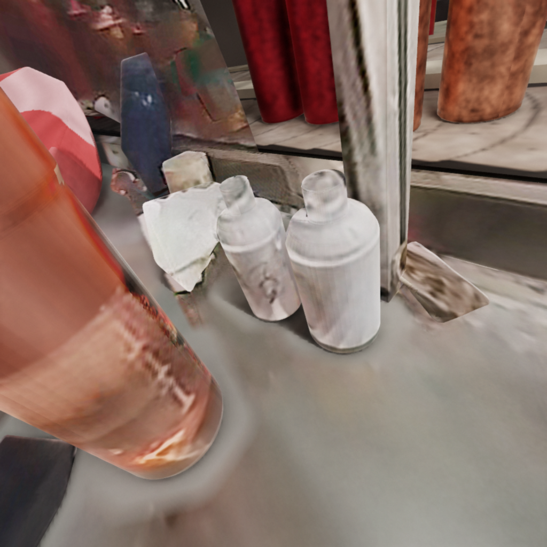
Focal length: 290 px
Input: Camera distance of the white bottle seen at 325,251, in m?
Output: The camera is 0.153 meters from the white bottle seen at 325,251.
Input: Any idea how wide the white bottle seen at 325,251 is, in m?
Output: I'd say 0.050 meters.
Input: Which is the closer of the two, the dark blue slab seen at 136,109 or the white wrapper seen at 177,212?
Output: The white wrapper is in front.
